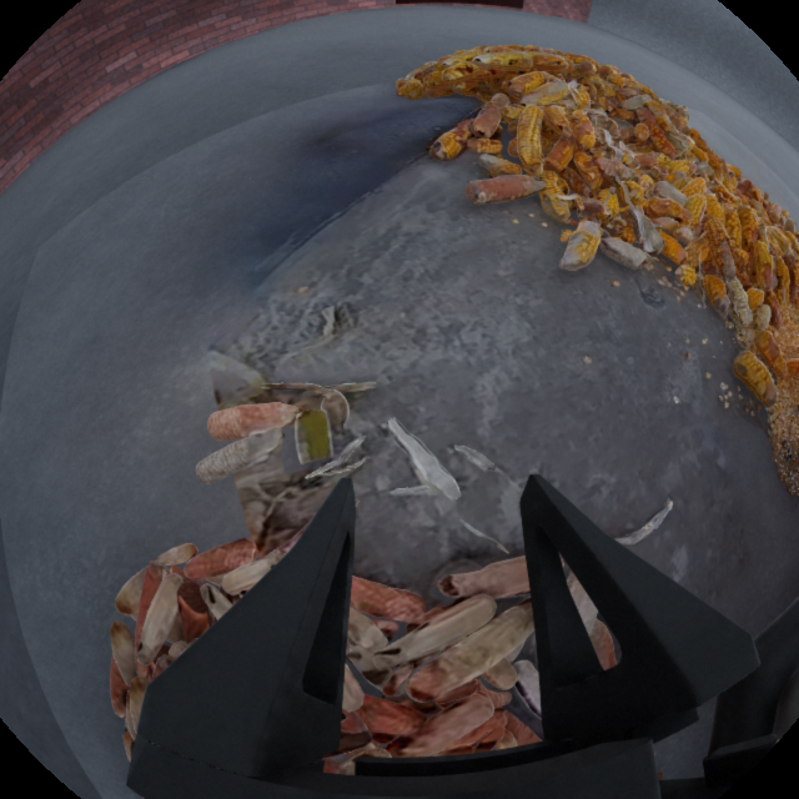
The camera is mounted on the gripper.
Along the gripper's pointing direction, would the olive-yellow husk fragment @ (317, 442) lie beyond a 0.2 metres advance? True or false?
false
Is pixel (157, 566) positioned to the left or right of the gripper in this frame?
left
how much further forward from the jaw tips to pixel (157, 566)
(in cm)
2.5
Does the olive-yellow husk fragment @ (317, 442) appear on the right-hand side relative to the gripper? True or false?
false
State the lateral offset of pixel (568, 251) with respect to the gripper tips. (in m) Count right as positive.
0.169
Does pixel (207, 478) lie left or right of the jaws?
left
